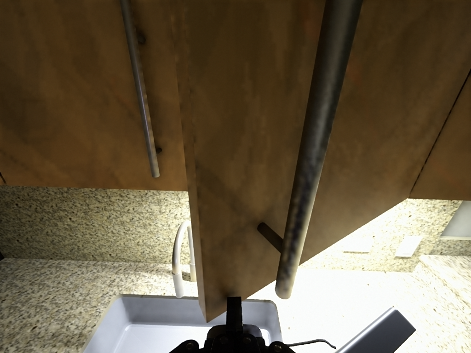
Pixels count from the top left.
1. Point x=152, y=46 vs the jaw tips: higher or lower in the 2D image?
Point x=152, y=46 is higher in the 2D image.
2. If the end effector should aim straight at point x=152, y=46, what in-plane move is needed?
Before approaching point x=152, y=46, the arm must first move 11.6 cm to the left and 29.8 cm up.
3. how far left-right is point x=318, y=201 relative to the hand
The side offset from the fingertips to point x=318, y=201 works out to 7.9 cm to the right.
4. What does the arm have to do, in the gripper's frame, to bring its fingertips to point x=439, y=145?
For the jaws to reach point x=439, y=145, they need to travel 33.9 cm to the right, 17.3 cm up and 13.7 cm forward.
